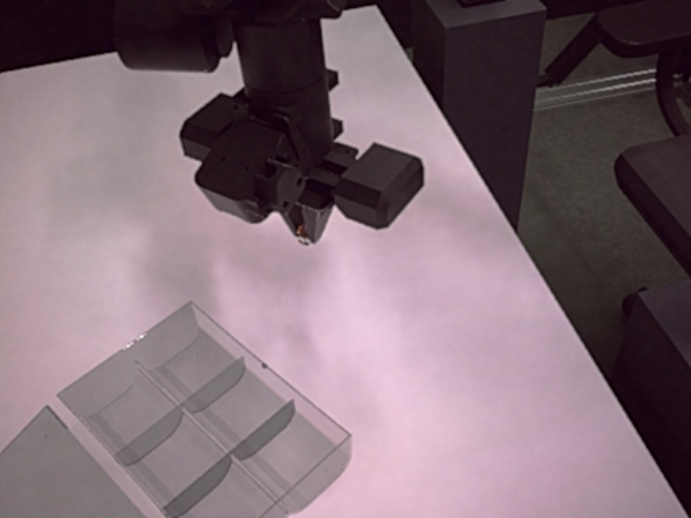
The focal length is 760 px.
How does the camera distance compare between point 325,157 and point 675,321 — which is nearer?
point 325,157

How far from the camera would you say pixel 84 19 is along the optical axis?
1639 millimetres

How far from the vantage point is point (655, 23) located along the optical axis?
105.4 centimetres

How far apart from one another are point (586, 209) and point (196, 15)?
1302 mm

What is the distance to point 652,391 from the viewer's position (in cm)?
65.0

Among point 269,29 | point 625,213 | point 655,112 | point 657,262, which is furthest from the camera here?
point 655,112

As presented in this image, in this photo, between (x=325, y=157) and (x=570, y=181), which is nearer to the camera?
(x=325, y=157)

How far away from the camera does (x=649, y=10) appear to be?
1.08m

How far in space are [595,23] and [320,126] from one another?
712 millimetres

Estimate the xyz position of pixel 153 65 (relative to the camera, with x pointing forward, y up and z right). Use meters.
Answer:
(0.494, 0.127, -0.126)

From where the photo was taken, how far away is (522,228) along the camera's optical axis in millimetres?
1589

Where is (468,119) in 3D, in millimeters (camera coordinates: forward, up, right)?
(1083, 200, 177)

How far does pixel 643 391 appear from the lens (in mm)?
666

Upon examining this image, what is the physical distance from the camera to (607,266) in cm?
149.9

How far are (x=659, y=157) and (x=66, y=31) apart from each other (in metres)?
1.23

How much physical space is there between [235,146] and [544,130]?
1444 millimetres

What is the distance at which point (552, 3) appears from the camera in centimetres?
212.8

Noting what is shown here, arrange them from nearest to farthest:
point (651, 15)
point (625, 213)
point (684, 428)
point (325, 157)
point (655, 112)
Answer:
point (325, 157) → point (684, 428) → point (651, 15) → point (625, 213) → point (655, 112)

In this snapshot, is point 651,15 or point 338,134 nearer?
point 338,134

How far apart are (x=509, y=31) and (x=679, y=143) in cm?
29.6

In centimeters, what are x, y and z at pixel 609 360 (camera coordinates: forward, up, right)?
(134.2, -18.1, 46.9)

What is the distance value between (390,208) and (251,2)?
158 mm

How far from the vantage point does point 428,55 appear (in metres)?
1.07
